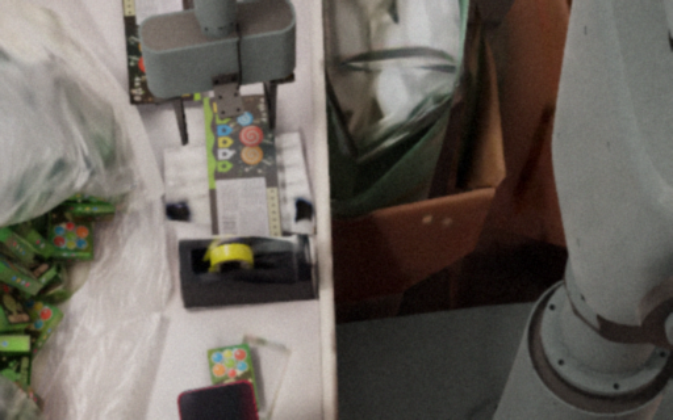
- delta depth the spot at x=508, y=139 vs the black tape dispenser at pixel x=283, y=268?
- 49 cm.
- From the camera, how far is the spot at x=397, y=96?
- 236 cm.
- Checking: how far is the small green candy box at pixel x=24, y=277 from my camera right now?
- 202 cm.
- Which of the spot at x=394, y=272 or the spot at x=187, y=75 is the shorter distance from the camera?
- The spot at x=187, y=75.
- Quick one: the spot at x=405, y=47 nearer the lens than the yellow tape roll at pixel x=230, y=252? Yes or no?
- No.
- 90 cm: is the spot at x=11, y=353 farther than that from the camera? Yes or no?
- Yes.
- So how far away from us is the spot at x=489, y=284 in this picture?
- 271 cm.
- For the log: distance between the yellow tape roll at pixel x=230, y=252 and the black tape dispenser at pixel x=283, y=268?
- 7 cm.
